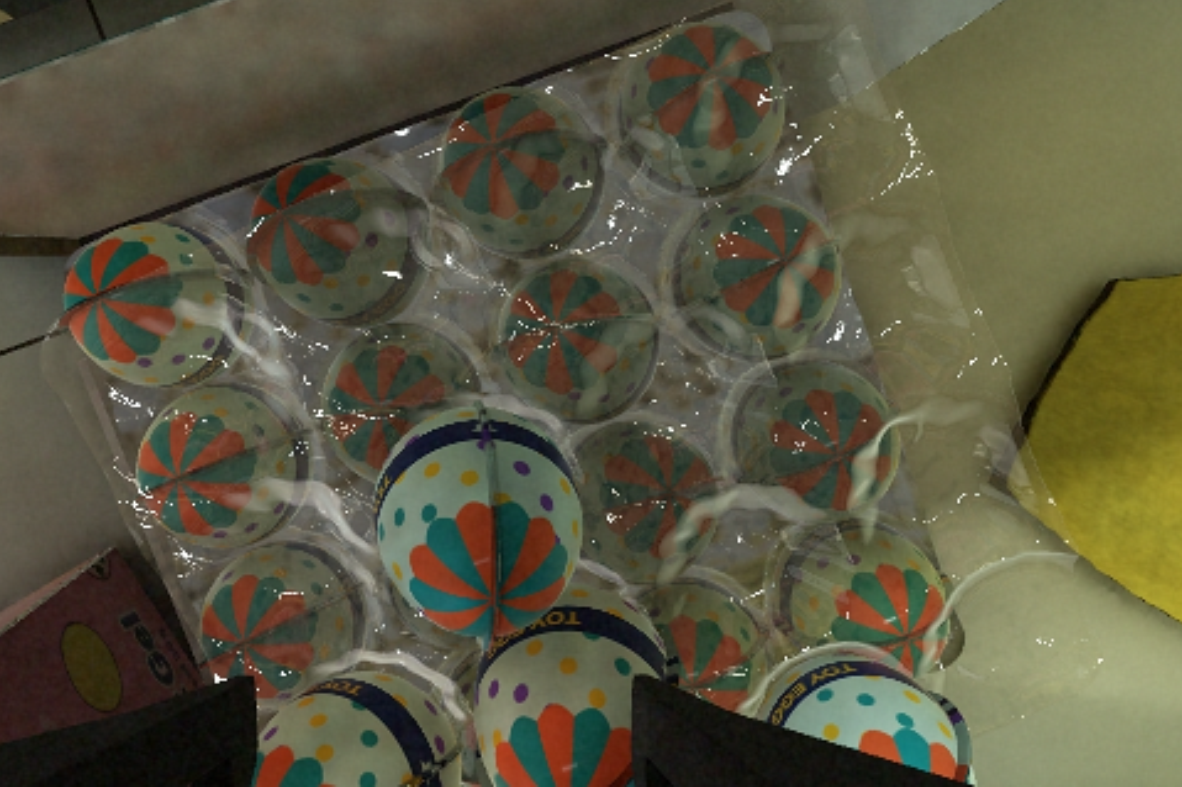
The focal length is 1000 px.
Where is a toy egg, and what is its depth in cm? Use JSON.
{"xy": [514, 551], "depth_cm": 20.3}
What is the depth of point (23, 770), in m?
0.094
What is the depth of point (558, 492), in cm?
21.9
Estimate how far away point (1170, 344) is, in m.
0.332
